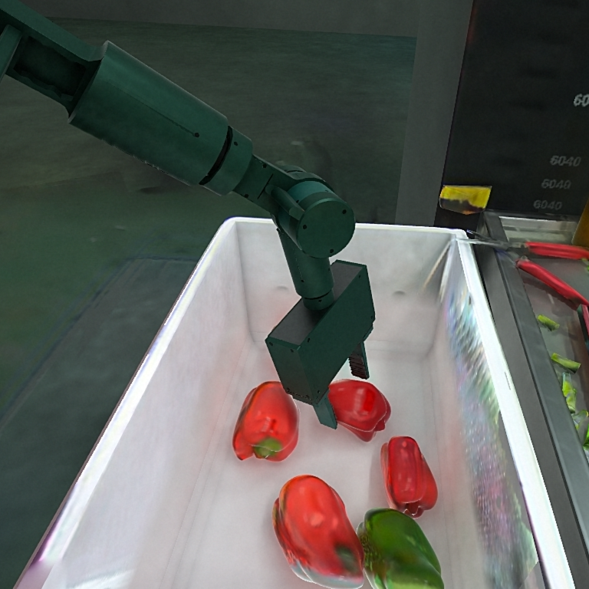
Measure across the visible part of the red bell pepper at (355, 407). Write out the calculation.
Physical size ~ 6.6 cm
Endpoints: (342, 426), (372, 385)
Size in the image = sqrt((372 - 342)**2 + (426 - 385)**2) = 51 px
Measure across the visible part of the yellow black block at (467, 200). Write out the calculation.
Physical size ~ 7.2 cm
Endpoints: (438, 200), (488, 200)
Size in the image = 488 - 438 = 50 px
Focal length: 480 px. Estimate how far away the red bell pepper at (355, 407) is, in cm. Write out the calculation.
Distance from the camera = focal length * physical size / size in the image = 480 * 6.6 / 51 = 62.1 cm
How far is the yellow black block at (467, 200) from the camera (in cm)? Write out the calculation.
Distance from the camera = focal length * physical size / size in the image = 480 * 7.2 / 50 = 69.1 cm
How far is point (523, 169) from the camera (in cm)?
69.2
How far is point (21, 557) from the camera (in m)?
1.058
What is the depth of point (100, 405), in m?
1.400
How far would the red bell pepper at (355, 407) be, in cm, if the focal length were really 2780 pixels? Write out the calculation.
Distance from the camera = focal length * physical size / size in the image = 2780 * 6.6 / 51 = 359.8 cm
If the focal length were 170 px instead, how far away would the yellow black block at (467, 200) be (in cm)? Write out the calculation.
Distance from the camera = focal length * physical size / size in the image = 170 * 7.2 / 50 = 24.5 cm
